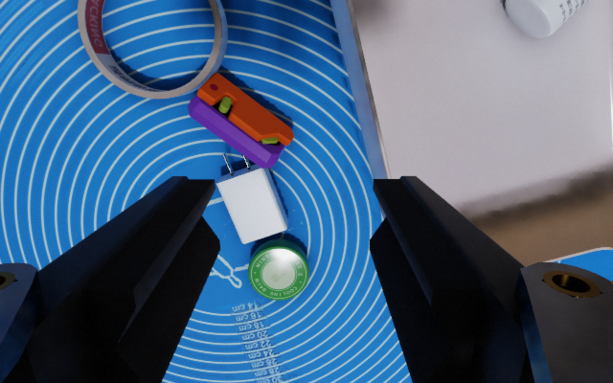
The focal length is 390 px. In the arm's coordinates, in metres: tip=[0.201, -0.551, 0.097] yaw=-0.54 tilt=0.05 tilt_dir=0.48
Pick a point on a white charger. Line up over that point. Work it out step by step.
White charger: pixel (264, 218)
Where the gripper would land: (295, 130)
Error right in the image ≈ -0.022 m
Error up in the image ≈ -0.059 m
Image right, in the arm's axes = (cos(yaw), sin(yaw)) = (cos(-0.54), sin(-0.54)) = (0.858, -0.514)
Image up, in the arm's axes = (-sin(yaw), cos(yaw)) = (0.514, 0.858)
Move = error right × image right + error up × image up = -0.022 × (0.858, -0.514) + (-0.059) × (0.514, 0.858) = (-0.049, -0.039) m
Target = tip + move = (0.201, -0.551) + (-0.049, -0.039) = (0.152, -0.590) m
Length of the move = √((-0.049)² + (-0.039)²) = 0.063 m
Already lined up (within 0.02 m)? 0.063 ≥ 0.02, so no
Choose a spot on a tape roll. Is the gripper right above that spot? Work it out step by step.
Tape roll: pixel (115, 76)
Where the gripper would land: (295, 130)
Error right in the image ≈ -0.112 m
Error up in the image ≈ 0.037 m
Image right, in the arm's axes = (cos(yaw), sin(yaw)) = (cos(-0.54), sin(-0.54)) = (0.858, -0.514)
Image up, in the arm's axes = (-sin(yaw), cos(yaw)) = (0.514, 0.858)
Move = error right × image right + error up × image up = -0.112 × (0.858, -0.514) + 0.037 × (0.514, 0.858) = (-0.077, 0.089) m
Target = tip + move = (0.201, -0.551) + (-0.077, 0.089) = (0.124, -0.462) m
Length of the move = √((-0.077)² + 0.089²) = 0.118 m
Lined up (within 0.02 m)? 0.118 ≥ 0.02, so no
